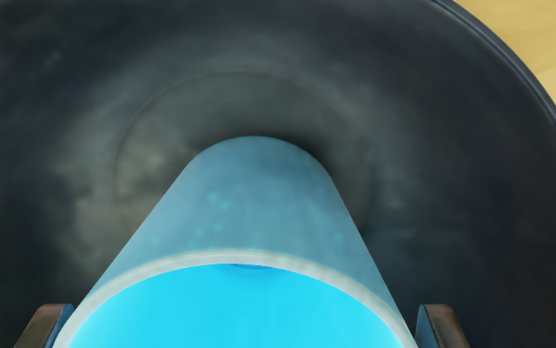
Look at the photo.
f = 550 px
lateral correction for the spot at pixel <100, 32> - Left
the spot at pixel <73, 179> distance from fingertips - 3.0 in
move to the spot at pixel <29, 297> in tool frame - 2.8 in to the left; 0.8 in down; 1.2 in forward
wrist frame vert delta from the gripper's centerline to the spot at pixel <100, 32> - 2.4 in up
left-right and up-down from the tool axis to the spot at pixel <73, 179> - 2.3 in to the left; 0.5 in up
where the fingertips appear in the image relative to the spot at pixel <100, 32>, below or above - Below
